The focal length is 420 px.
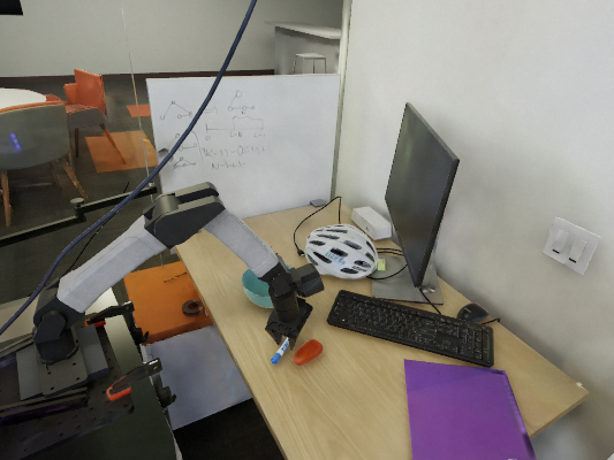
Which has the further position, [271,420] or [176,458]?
[271,420]

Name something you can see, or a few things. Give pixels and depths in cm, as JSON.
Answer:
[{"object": "black keyboard", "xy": [457, 331], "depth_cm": 113.3}, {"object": "white rectangular box", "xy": [361, 214], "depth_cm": 162.6}, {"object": "black computer monitor", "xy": [436, 171], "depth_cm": 98.4}, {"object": "white bike helmet", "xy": [355, 247], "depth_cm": 135.0}]

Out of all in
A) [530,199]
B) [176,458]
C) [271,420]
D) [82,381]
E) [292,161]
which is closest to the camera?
[176,458]

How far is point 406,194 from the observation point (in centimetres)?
122.5

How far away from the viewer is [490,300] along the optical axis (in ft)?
4.283

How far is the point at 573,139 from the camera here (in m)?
0.978

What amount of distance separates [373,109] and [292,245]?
24.73 inches

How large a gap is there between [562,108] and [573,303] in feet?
1.635

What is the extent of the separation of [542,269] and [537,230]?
0.110 meters

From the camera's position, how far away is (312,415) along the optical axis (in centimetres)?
91.6

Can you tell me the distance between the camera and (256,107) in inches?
59.85

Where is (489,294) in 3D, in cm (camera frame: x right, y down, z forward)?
(58.1, 20.8, 130.5)

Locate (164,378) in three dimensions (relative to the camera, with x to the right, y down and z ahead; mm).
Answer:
(-515, 539, 1529)

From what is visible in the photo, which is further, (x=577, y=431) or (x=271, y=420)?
(x=577, y=431)

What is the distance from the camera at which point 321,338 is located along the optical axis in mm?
1119

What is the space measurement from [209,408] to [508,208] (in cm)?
137.3

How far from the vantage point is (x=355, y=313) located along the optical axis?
1.178m

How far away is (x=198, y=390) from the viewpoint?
1641mm
